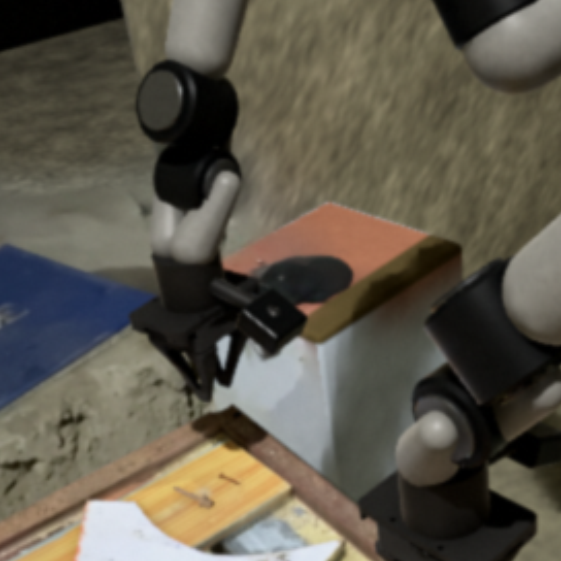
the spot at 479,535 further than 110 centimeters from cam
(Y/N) N
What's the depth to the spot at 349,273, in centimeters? 157.1 centimeters
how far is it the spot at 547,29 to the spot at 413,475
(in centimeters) 34.0 centimeters
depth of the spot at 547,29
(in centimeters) 70.5 centimeters
